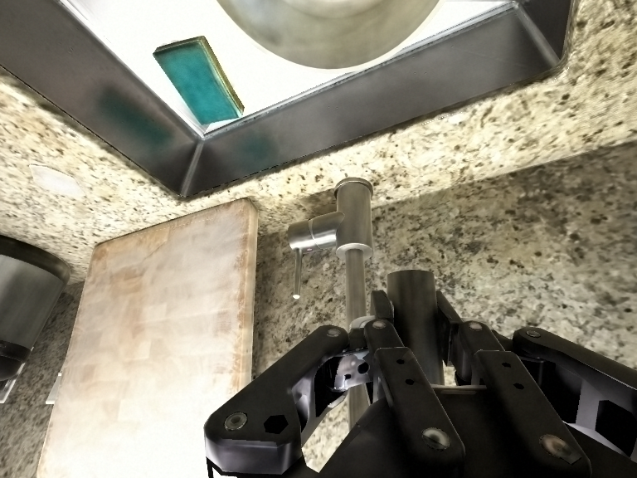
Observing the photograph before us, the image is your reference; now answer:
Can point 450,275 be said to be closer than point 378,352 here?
No

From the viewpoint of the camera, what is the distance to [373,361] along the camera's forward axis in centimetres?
9.9

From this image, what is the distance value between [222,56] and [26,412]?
754 millimetres

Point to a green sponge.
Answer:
[183,65]

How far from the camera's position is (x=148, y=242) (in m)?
0.535

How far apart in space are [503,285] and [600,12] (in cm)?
25.7

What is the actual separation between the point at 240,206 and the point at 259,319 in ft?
0.572

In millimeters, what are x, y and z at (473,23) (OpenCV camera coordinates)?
(202, -278, 370)

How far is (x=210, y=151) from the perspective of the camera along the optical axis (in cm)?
53.3

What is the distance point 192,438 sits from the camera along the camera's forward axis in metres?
0.369

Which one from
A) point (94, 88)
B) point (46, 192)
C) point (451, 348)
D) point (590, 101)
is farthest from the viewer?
point (46, 192)

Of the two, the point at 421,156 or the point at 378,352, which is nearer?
the point at 378,352

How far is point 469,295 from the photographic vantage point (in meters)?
0.333

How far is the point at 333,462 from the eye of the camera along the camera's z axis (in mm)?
65

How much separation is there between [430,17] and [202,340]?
45.8 centimetres

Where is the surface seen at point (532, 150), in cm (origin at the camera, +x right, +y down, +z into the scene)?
(26.8, -10.9, 34.9)

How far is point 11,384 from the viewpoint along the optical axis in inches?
27.19

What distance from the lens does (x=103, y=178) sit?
0.448m
